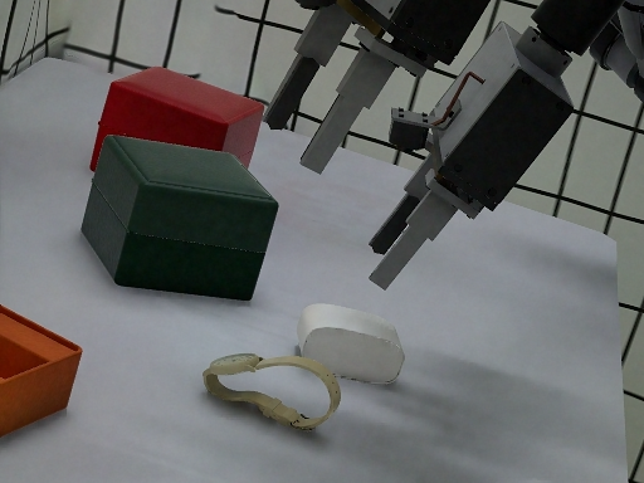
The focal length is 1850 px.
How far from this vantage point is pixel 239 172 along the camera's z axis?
1.346m

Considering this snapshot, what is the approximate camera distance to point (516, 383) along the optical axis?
1.341m

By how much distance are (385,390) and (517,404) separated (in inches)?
4.14

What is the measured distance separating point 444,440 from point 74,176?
445 millimetres

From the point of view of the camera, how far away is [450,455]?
1184 mm

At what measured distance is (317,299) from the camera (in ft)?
4.551

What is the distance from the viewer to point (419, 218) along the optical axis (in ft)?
3.923

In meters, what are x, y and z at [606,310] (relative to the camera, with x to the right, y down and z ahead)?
(0.240, 0.058, 1.565)

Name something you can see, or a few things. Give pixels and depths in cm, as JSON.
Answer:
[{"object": "cream watch", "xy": [282, 418], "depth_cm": 115.1}, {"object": "white watch cushion", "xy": [354, 356], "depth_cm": 125.1}, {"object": "green watch box", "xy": [146, 216], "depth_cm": 128.1}]

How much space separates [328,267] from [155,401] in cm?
35.7

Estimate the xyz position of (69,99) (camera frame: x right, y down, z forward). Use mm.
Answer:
(-231, -130, 1698)

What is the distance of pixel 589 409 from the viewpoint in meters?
1.332

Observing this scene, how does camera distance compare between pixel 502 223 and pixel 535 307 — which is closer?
pixel 535 307

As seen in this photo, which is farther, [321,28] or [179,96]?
[179,96]

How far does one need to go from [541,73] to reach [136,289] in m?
0.330

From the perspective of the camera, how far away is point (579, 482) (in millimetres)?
1202

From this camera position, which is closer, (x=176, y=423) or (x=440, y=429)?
(x=176, y=423)

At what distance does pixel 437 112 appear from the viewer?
127.1cm
